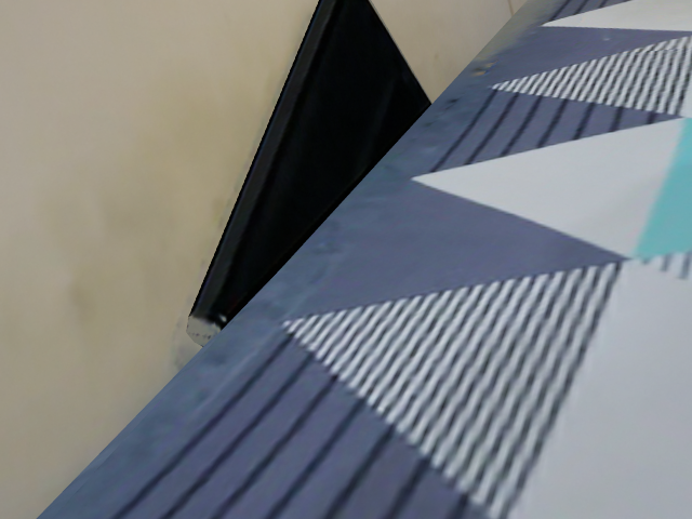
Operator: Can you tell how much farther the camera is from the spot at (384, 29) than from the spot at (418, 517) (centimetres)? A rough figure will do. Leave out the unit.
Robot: 36
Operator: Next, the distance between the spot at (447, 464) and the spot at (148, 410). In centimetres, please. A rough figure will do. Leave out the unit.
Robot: 21
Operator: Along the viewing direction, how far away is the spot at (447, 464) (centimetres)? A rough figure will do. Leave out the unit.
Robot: 23
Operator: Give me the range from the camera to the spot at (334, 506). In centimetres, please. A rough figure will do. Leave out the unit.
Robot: 22
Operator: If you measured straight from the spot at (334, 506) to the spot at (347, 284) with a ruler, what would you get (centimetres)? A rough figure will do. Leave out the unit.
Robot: 14
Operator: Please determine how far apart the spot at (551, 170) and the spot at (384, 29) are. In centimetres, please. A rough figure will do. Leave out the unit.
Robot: 27
